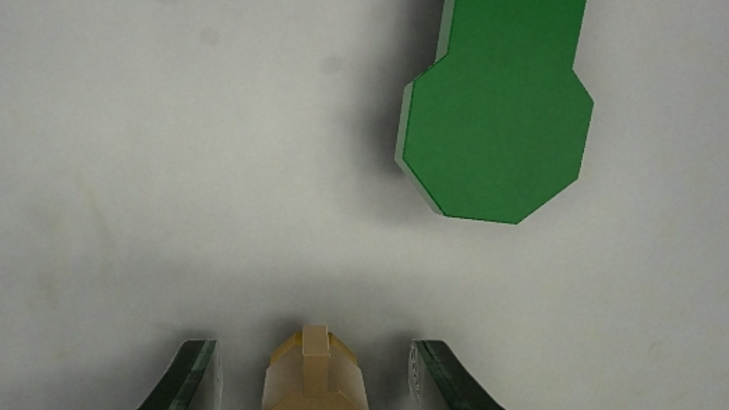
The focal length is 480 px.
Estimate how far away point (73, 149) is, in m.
0.105
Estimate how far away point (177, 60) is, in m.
0.099
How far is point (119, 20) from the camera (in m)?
0.097
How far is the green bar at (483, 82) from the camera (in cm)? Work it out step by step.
Physical span ≈ 2.7 cm
Endpoints: (420, 75), (589, 95)
Span in the image = √((589 − 420)² + (95 − 75)²) = 170 px
Depth = focal length × physical span / span in the image = 480 × 2.7 / 170 = 7.6 cm
